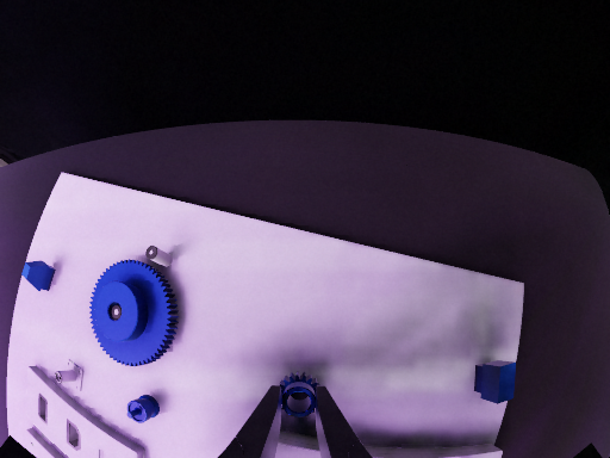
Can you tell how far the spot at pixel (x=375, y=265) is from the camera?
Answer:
14.3 cm
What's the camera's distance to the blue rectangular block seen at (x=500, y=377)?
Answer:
9.5 cm
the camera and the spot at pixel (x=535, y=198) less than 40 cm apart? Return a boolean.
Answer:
true
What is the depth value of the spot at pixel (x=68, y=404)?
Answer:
9.9 cm
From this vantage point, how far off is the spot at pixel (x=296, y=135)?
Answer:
17.9 cm
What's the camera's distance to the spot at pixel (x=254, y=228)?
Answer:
15.0 cm
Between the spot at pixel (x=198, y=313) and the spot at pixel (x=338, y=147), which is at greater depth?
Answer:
the spot at pixel (x=338, y=147)
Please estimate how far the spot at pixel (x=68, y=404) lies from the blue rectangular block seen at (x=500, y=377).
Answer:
26.1 cm
